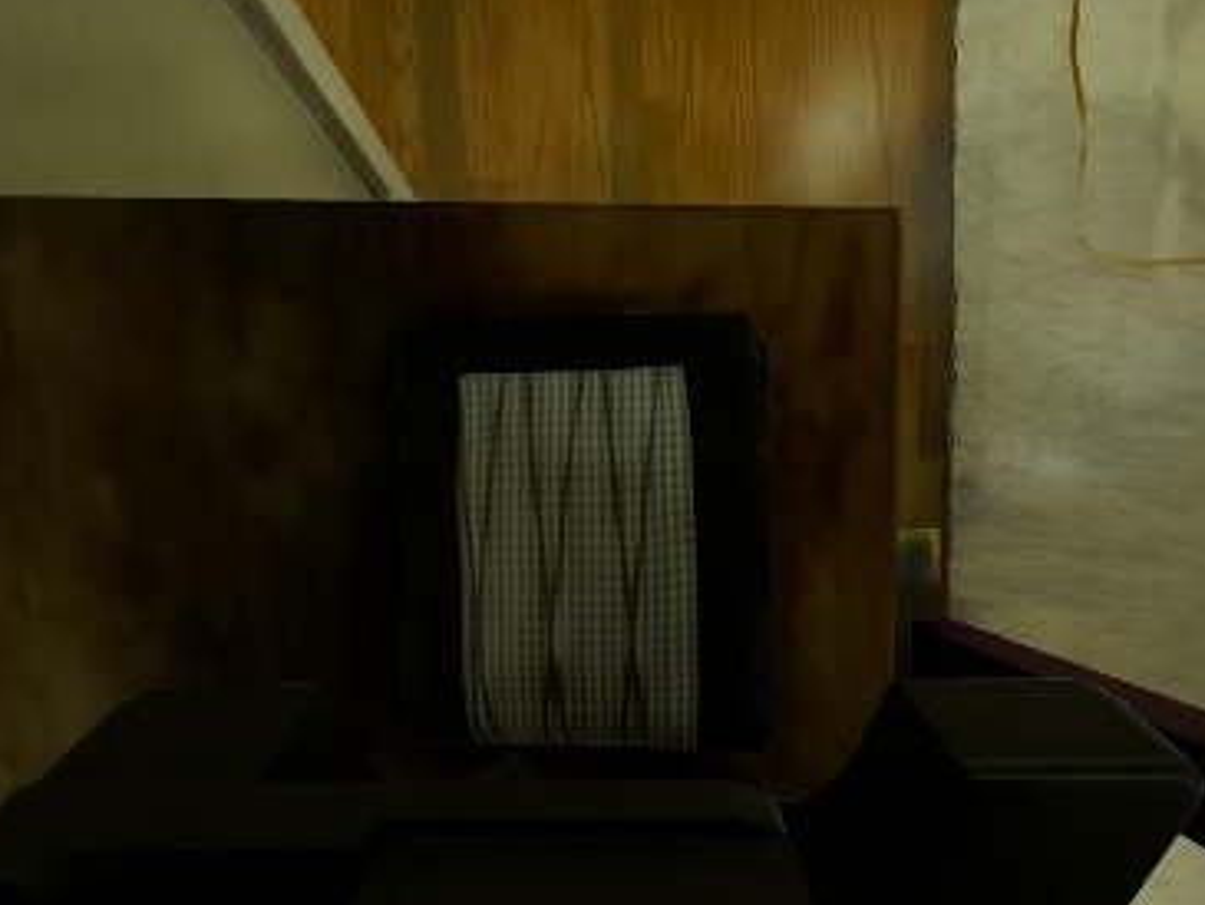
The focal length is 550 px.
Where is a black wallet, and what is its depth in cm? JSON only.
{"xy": [559, 615], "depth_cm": 12.6}
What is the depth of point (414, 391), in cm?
13.4
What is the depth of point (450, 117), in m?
0.90
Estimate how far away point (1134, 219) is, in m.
0.89
